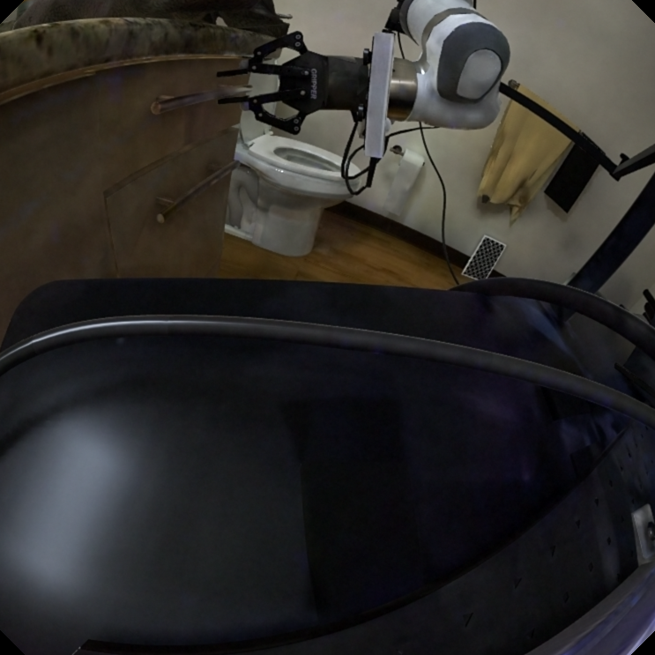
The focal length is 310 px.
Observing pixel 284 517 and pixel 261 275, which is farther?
pixel 261 275

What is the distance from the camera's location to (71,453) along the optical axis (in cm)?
6.7

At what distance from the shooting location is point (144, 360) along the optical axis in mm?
96

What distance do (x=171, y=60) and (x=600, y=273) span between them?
0.438 meters

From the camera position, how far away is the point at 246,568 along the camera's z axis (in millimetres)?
66

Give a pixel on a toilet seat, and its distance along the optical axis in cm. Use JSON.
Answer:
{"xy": [265, 154], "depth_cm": 96.7}

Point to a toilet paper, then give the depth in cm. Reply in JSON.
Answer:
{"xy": [399, 183], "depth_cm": 138.6}

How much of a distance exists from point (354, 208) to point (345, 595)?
175.7 centimetres

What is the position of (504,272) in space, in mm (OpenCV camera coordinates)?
(1120, -345, 1703)

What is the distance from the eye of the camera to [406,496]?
0.092 m

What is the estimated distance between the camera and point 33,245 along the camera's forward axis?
0.150m

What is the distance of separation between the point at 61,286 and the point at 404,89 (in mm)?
364

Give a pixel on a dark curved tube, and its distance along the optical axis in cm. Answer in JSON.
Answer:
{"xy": [233, 323], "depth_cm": 7.5}

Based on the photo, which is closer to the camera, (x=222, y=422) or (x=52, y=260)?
(x=222, y=422)

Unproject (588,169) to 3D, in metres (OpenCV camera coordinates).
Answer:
(1.348, -0.815, 1.032)

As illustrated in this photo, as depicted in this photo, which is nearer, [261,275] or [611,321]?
[611,321]

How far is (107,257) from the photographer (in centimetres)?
25.5

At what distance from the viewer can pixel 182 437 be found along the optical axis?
0.278ft

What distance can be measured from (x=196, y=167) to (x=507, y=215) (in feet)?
5.457

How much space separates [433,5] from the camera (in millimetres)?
197

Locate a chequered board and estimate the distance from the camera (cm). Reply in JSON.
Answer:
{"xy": [492, 246], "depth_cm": 159.2}
